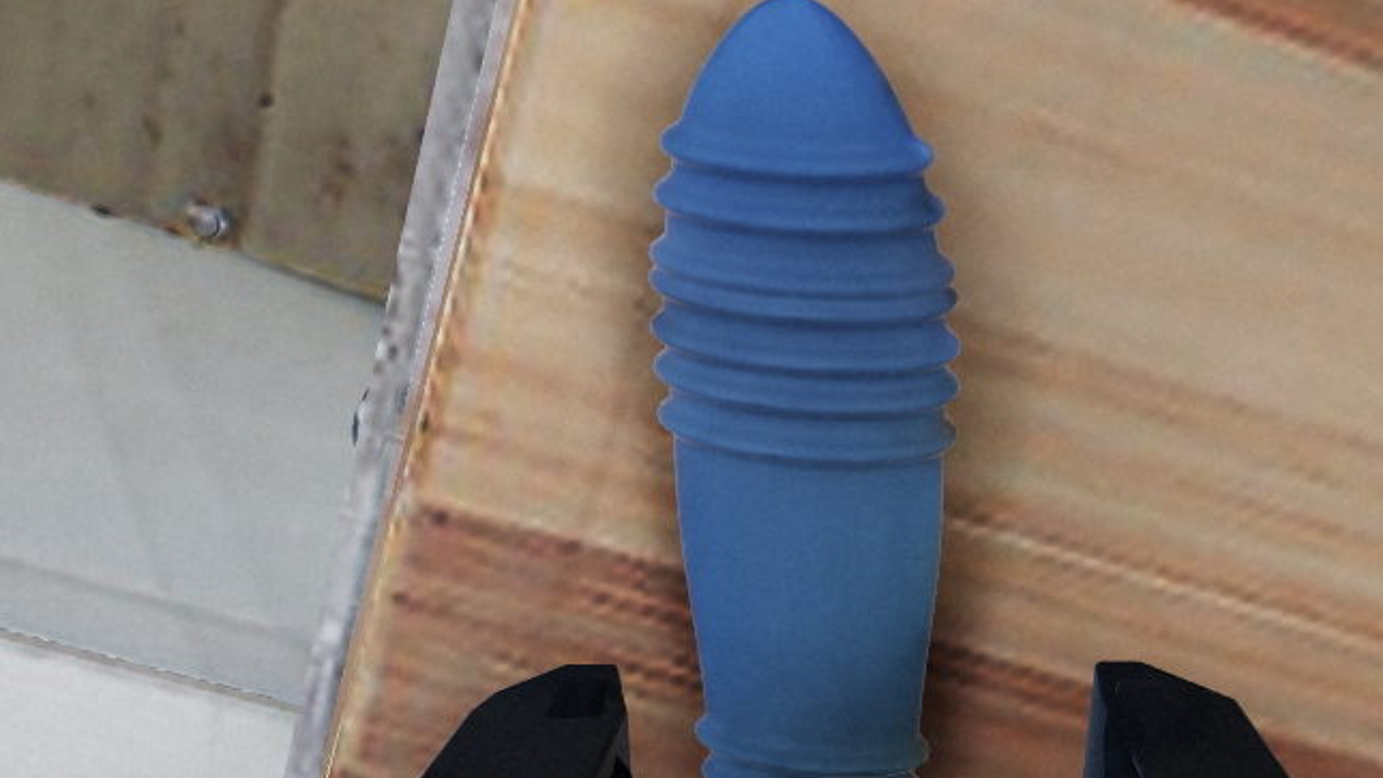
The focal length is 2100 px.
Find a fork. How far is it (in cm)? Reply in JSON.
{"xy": [792, 243], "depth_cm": 15.6}
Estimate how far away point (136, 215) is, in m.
0.296
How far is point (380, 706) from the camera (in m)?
0.197
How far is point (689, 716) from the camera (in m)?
0.198
